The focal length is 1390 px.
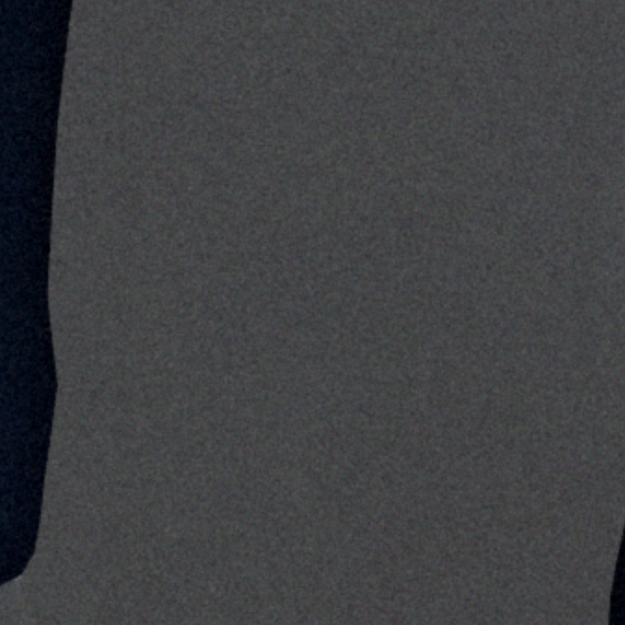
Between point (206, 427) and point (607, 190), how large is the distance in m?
0.029

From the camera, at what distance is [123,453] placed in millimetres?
86

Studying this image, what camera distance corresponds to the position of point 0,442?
3.94 inches

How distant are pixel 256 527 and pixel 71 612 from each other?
13 millimetres

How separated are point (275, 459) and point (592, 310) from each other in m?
0.023

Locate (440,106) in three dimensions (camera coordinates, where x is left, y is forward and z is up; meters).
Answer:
(-0.008, 0.085, 0.012)

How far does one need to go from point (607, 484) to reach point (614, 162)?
2.3cm

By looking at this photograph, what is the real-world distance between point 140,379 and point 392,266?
0.68 inches

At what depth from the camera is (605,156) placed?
0.290 feet

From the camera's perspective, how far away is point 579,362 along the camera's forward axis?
9.3cm

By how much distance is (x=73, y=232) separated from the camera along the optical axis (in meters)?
0.080

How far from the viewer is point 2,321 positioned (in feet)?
0.316

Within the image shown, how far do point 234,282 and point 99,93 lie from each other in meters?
0.014

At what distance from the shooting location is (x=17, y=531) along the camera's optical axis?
10.3 centimetres

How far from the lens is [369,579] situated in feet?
0.317

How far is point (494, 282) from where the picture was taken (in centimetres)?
9.0

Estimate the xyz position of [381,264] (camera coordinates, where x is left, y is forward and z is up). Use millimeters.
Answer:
(-4, 88, 3)

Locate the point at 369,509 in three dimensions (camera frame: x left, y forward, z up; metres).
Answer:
(-0.004, 0.094, -0.013)
